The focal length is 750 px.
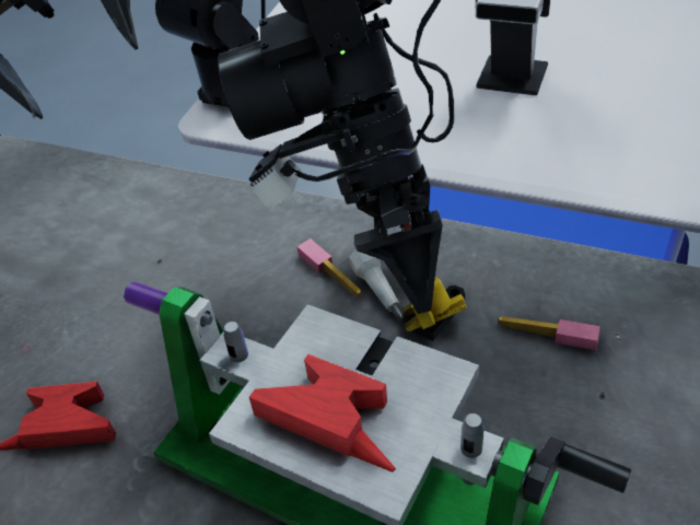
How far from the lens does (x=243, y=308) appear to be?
619mm

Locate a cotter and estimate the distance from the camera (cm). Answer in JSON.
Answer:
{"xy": [314, 252], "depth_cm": 64.3}

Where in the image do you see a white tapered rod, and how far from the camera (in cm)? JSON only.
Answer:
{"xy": [383, 292], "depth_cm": 60.2}

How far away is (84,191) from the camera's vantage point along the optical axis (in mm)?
751

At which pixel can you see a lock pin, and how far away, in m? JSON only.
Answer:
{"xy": [133, 290], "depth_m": 0.476}

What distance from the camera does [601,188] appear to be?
0.680 meters

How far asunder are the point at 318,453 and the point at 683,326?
1.035 ft

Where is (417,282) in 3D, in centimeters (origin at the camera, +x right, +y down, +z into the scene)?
(4.8, 1.4, 53.5)

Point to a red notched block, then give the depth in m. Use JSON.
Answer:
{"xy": [53, 419], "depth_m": 0.533}

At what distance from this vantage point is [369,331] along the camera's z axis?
478 mm

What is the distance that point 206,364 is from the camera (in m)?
0.472

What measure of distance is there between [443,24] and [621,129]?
0.905ft

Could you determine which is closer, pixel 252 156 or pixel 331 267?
pixel 331 267

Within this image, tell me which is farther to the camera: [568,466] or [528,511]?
[528,511]

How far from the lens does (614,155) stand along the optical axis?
709 mm

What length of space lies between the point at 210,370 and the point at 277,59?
8.05 inches

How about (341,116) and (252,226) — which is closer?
(341,116)

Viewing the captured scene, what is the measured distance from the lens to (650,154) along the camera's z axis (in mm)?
705

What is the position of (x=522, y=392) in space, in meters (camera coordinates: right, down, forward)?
(0.124, 0.093, 0.538)

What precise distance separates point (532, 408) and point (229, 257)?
293mm

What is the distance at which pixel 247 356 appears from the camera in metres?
0.470

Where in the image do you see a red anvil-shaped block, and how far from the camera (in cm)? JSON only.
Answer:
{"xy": [305, 412], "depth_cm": 41.5}
